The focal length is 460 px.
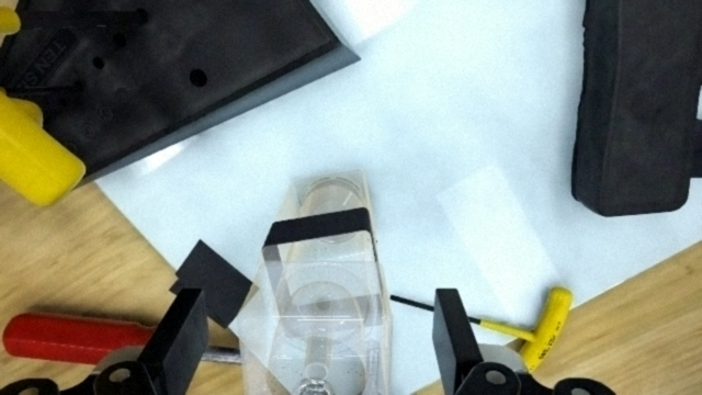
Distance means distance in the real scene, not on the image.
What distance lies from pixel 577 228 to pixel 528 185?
0.04m

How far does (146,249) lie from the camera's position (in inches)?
11.73

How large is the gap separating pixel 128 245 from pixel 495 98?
243mm

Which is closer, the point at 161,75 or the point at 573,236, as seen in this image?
the point at 161,75

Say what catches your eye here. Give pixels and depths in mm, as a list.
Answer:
- clear plastic container (318, 251): 175 mm
- yellow hex key (540, 349): 305 mm

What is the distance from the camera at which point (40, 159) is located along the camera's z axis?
114 millimetres

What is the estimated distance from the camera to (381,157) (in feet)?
0.89

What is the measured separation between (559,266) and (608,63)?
12.9 cm

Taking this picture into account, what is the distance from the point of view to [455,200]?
281 mm

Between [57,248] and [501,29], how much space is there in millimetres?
301

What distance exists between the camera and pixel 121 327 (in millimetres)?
299

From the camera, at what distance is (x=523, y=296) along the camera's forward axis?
1.000 ft

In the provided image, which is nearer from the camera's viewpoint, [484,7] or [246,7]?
[246,7]

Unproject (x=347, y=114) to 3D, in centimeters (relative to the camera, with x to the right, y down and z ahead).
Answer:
(-0.2, -4.7, 26.3)

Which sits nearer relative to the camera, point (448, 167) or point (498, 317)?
point (448, 167)

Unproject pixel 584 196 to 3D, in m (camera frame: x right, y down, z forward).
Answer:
(0.133, 0.000, 0.264)

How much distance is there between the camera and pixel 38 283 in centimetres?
30.7

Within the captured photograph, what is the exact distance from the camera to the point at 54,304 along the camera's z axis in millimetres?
312
